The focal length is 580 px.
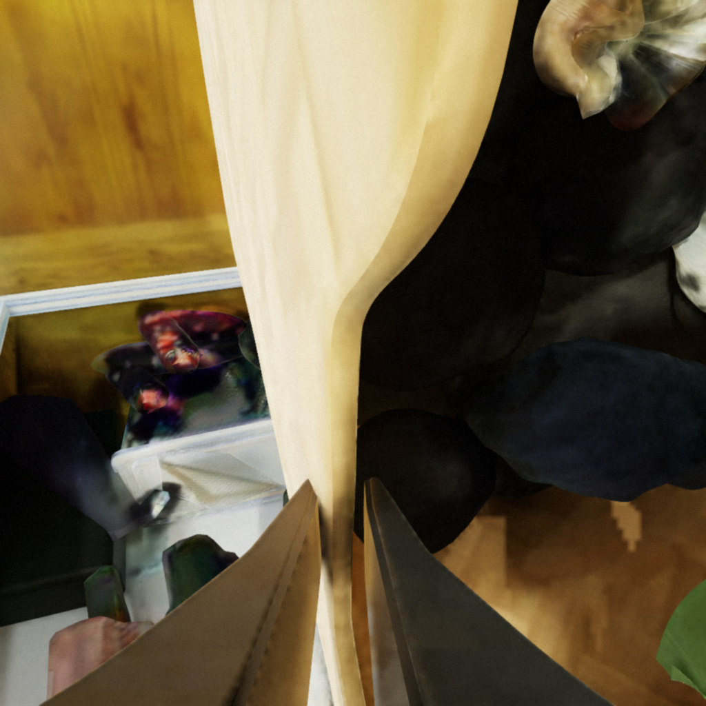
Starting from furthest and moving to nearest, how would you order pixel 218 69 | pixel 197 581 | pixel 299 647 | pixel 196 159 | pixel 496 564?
1. pixel 196 159
2. pixel 197 581
3. pixel 496 564
4. pixel 218 69
5. pixel 299 647

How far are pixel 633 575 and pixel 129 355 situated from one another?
170.3 cm

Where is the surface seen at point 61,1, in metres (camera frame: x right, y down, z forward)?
(-0.587, -0.708, 1.174)

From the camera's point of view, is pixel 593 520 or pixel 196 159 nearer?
pixel 593 520

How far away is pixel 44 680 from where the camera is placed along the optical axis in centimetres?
152.9

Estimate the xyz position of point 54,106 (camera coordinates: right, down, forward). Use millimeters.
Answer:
(-665, -549, 1298)

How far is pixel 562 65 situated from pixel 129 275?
1680mm

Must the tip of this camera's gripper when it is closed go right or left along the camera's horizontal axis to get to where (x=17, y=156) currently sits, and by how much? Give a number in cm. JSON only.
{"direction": "left", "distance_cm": 77.4}

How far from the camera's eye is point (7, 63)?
122.1 centimetres

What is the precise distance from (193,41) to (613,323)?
1304 mm

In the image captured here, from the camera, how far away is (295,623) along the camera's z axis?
0.242 feet

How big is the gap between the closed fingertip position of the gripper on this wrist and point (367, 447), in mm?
90

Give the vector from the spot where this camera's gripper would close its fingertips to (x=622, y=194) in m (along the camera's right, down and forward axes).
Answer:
(0.075, -0.070, 0.042)

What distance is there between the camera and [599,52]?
94 mm

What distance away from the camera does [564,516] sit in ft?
0.87

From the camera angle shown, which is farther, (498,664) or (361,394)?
(361,394)

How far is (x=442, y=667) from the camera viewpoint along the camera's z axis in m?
0.05

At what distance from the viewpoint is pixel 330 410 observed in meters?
0.07

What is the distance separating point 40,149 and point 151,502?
0.93 metres

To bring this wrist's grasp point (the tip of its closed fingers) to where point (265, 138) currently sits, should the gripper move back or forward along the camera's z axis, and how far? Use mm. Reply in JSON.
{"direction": "back", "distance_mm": 24}

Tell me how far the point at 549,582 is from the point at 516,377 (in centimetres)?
10.8

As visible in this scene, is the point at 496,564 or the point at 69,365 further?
the point at 69,365

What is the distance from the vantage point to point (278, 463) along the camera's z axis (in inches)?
71.98

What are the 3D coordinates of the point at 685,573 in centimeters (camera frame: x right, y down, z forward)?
(14.0, 9.2, 24.4)

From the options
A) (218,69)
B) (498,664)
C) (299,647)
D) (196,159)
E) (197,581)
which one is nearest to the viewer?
(498,664)

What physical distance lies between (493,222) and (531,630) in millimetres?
172

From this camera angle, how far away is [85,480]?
1.67m
